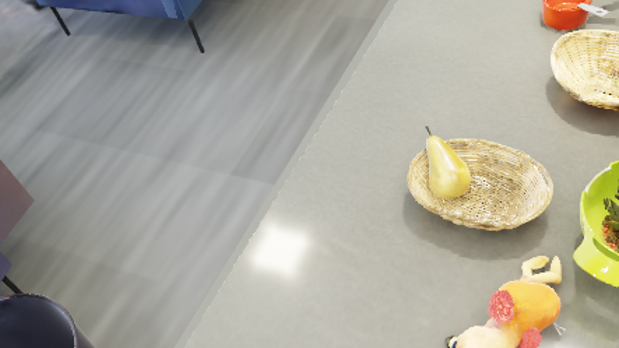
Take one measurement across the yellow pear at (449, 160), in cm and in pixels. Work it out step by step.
Actual size ~ 5.2 cm
Endpoints: (429, 162), (462, 160)
Apparent size = sqrt((462 - 429)**2 + (162 - 160)**2) = 33 px
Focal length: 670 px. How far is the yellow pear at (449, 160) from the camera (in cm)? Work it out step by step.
Depth = focal length * actual size / apparent size = 670 * 5.2 / 33 = 105.6 cm
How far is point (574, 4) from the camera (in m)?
1.301
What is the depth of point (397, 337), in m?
0.955
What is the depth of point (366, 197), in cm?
111.9
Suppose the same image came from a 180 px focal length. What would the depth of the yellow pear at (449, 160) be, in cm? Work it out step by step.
Depth = focal length * actual size / apparent size = 180 * 5.2 / 33 = 28.4 cm
